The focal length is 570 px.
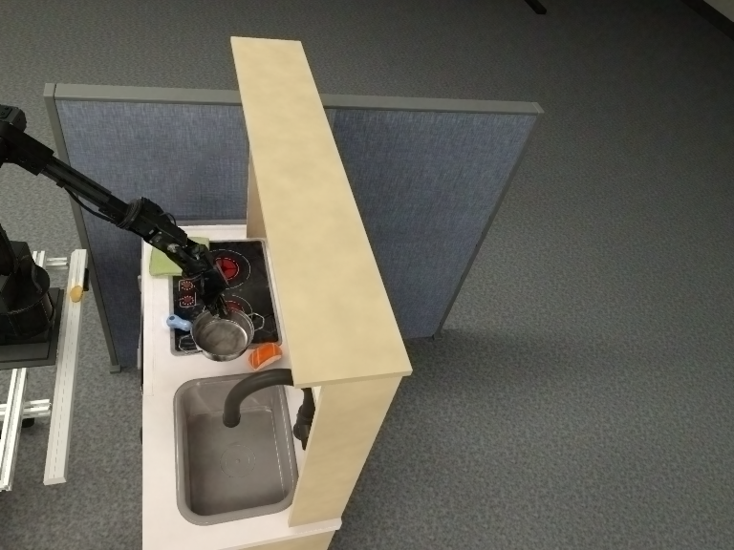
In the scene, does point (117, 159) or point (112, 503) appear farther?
point (112, 503)

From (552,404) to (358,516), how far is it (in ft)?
2.49

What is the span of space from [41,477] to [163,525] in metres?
0.82

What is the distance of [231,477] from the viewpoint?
3.053 ft

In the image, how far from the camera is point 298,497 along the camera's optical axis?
2.458 feet

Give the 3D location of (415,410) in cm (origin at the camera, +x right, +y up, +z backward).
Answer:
(14.9, -41.8, -174.5)

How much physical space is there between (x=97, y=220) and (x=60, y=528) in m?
0.75

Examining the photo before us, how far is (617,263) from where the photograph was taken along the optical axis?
2411 millimetres

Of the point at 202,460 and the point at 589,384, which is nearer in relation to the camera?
the point at 202,460

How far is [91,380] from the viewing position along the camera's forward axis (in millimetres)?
1610

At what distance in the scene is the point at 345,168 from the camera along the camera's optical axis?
129.2 centimetres

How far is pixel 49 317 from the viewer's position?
946 mm

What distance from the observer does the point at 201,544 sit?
2.616ft

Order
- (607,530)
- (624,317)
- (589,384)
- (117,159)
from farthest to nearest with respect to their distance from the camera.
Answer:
(624,317)
(589,384)
(607,530)
(117,159)

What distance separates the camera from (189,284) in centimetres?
109.1

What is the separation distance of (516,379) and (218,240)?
116.1 centimetres

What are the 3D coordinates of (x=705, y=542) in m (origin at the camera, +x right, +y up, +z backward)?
(0.979, -0.775, -1.634)
